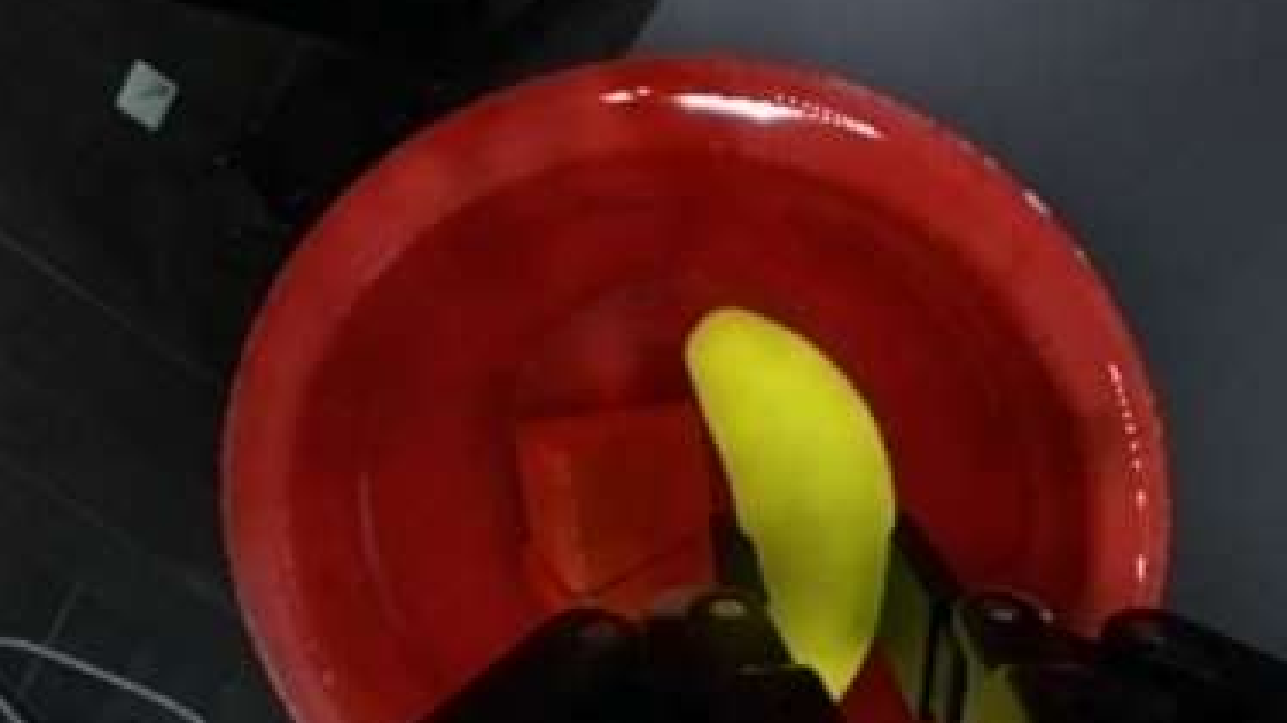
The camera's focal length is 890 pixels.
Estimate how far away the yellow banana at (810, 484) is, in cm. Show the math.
Physical size: about 6.4 cm
Endpoints: (755, 313), (866, 654)
Size in the image = sqrt((866 - 755)^2 + (654 - 313)^2) = 359 px
Depth = focal length * physical size / size in the image = 890 * 6.4 / 359 = 15.9 cm
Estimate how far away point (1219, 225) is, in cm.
18.9
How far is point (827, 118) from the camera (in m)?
0.14
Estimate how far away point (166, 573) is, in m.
1.11
